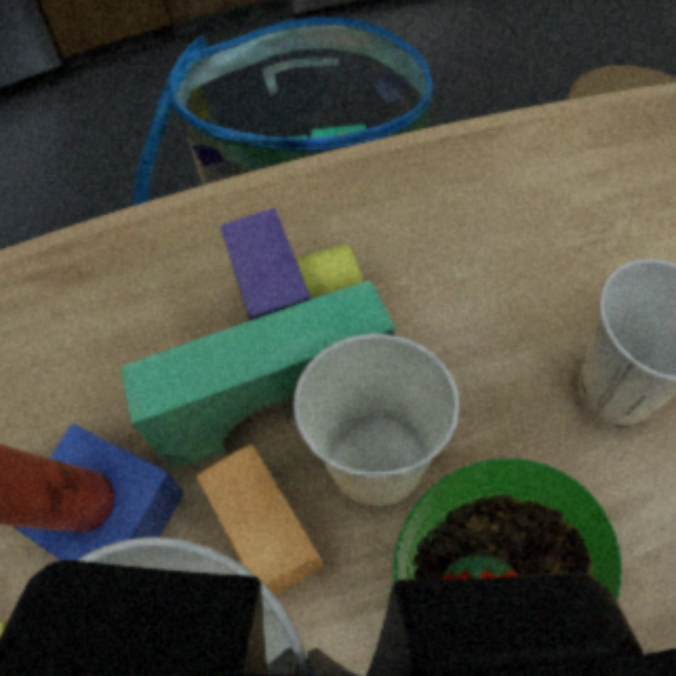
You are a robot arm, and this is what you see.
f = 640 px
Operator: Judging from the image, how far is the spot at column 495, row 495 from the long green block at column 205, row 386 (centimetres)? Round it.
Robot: 18 cm
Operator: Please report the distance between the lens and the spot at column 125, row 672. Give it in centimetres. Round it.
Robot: 4 cm
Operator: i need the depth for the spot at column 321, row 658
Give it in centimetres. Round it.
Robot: 13 cm
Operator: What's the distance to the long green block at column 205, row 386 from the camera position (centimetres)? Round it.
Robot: 33 cm
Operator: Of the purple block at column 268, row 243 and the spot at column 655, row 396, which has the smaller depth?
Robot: The spot at column 655, row 396
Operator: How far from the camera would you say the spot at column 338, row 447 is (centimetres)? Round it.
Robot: 38 cm
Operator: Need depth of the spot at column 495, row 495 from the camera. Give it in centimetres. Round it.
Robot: 35 cm
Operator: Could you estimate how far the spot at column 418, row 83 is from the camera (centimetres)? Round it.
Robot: 70 cm
